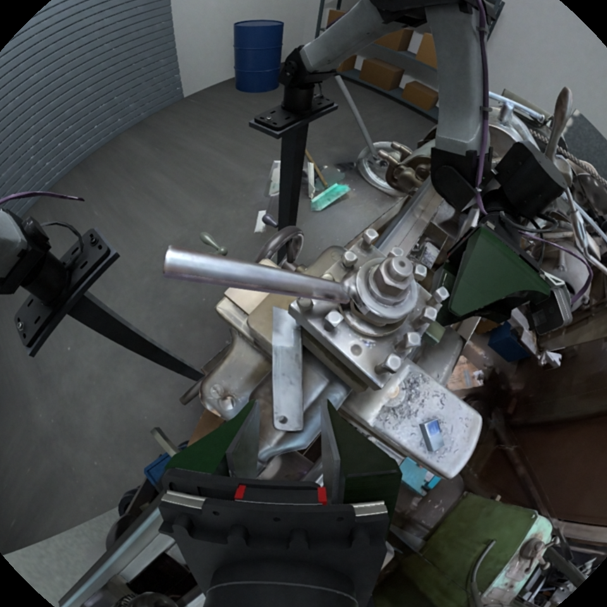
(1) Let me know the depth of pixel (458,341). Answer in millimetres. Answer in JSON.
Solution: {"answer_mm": 295}
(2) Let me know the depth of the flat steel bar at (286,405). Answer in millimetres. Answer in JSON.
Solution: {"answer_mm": 184}
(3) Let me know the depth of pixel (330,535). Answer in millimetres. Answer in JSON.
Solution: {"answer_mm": 68}
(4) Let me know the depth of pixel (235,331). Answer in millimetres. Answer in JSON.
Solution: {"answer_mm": 281}
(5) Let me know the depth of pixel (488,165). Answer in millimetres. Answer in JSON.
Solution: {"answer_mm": 256}
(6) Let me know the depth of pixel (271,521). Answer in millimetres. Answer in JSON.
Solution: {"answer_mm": 67}
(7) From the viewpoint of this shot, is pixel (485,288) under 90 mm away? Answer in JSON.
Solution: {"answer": false}
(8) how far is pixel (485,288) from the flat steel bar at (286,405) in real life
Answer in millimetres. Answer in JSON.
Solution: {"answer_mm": 182}
